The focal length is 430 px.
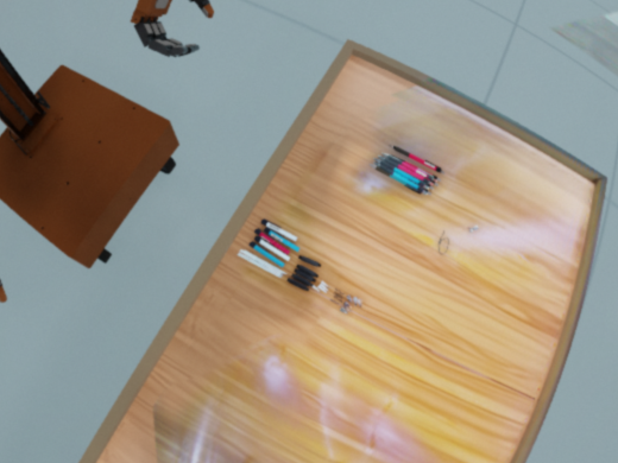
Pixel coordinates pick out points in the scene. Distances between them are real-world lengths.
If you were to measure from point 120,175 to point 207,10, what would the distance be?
0.636 meters

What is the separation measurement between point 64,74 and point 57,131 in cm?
27.9

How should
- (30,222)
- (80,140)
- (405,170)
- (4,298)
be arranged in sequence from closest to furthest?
(4,298) → (405,170) → (30,222) → (80,140)

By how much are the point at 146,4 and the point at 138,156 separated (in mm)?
593

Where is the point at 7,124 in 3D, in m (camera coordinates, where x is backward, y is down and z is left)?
(-1.186, -0.351, 1.026)

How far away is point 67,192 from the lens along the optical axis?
4.254 feet

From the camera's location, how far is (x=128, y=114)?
1.403 m

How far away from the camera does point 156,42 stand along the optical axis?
3.022 ft

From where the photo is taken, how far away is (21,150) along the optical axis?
1.304 meters

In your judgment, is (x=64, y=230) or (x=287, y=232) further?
(x=64, y=230)

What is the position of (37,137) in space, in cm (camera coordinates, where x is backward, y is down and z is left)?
(-133.9, -33.3, 99.8)

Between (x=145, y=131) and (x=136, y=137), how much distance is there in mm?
39

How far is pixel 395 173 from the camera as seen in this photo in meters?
0.945

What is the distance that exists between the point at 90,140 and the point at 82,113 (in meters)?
0.136

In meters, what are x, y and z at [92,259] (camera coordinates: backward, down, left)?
(-1.360, 0.107, 0.746)

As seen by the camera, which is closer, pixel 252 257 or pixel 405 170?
pixel 252 257

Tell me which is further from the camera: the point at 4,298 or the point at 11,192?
the point at 11,192

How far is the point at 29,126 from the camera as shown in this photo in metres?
1.307

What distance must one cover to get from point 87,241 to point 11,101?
0.555m

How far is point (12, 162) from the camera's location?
1.318m

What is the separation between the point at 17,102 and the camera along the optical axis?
1.216 m

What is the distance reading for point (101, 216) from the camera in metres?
1.290

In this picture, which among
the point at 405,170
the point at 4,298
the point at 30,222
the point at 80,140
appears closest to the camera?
the point at 4,298
